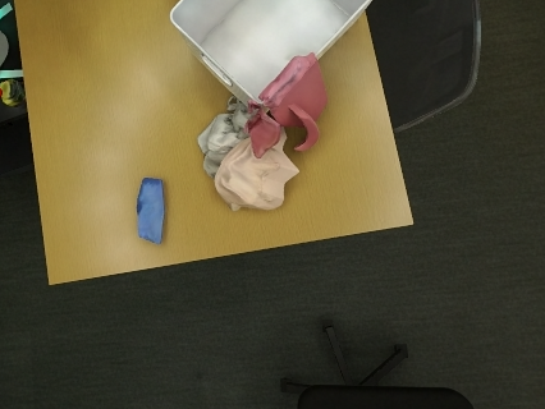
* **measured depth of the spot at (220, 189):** 0.695 metres
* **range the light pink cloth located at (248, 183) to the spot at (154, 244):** 0.290 metres
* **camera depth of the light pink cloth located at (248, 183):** 0.681 metres
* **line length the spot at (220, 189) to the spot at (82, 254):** 0.401 metres
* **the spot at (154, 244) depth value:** 0.737 metres
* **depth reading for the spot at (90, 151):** 0.722 metres
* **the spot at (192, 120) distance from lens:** 0.733 metres
